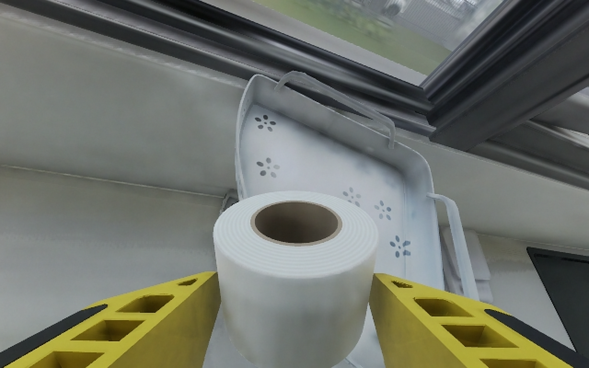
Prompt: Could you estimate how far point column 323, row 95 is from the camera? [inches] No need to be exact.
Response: The camera sees point column 323, row 95 at a depth of 10 inches.

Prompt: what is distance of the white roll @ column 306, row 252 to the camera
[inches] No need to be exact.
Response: The distance between the lens and the white roll @ column 306, row 252 is 3 inches.

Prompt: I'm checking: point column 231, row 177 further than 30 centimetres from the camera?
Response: Yes

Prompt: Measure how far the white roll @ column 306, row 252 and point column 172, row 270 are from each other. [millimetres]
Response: The real-world distance between the white roll @ column 306, row 252 and point column 172, row 270 is approximately 420 millimetres.

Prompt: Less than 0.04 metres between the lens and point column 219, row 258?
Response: No

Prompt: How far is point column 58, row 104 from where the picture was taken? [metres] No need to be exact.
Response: The depth of point column 58, row 104 is 0.26 metres.

